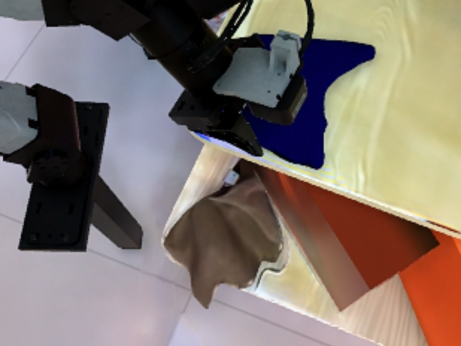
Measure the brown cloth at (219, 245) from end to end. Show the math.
Actual size: about 19.4 cm
Endpoints: (189, 275), (269, 199)
Apparent size = sqrt((269 - 189)^2 + (275 - 199)^2) = 110 px
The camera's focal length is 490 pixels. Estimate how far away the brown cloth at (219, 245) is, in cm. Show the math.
Distance from the camera = focal length * actual size / apparent size = 490 * 19.4 / 110 = 86.4 cm
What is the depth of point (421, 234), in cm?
64.1
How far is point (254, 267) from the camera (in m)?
0.865
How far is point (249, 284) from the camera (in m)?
0.856
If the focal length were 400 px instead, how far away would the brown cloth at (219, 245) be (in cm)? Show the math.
Distance from the camera = focal length * actual size / apparent size = 400 * 19.4 / 110 = 70.5 cm
